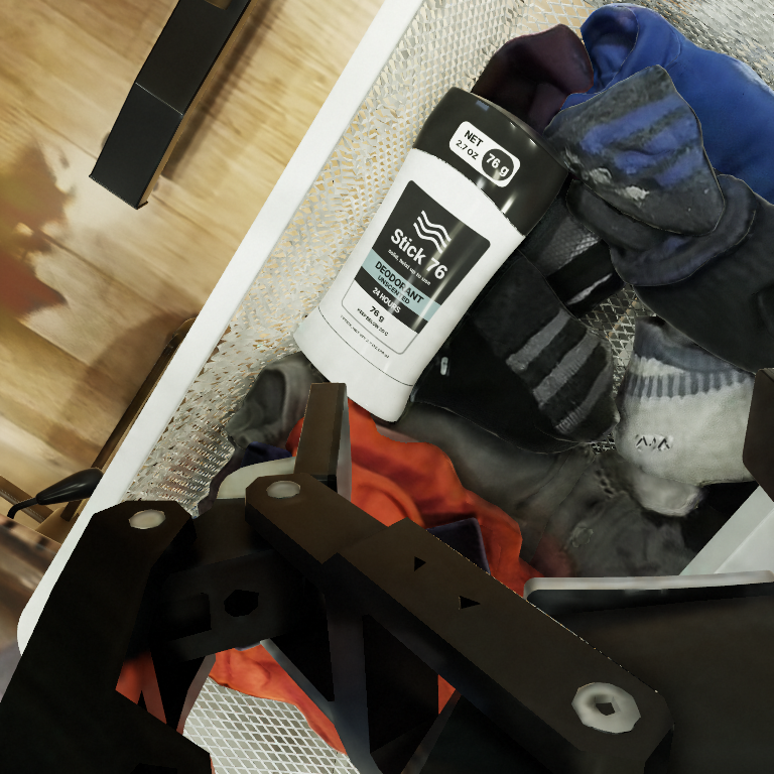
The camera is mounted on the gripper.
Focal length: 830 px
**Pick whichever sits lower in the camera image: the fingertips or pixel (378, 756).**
Pixel (378, 756).

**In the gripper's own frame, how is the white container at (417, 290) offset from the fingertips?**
1.3 cm to the left, 4.1 cm down, 19.6 cm forward.

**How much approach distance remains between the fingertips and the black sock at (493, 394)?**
19.3 cm.

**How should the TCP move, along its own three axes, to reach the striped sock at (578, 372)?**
5.9 cm to the right, 7.4 cm down, 18.1 cm forward.

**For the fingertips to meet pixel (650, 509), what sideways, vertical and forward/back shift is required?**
10.7 cm to the right, 15.6 cm down, 19.4 cm forward.

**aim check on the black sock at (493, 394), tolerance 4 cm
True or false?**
False.

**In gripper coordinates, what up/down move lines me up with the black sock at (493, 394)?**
9.1 cm down.

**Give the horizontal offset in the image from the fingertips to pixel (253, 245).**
7.8 cm to the left.

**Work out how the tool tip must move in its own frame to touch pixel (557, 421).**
5.1 cm to the right, 9.8 cm down, 17.8 cm forward.

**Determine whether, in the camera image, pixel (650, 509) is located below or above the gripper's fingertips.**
Below.

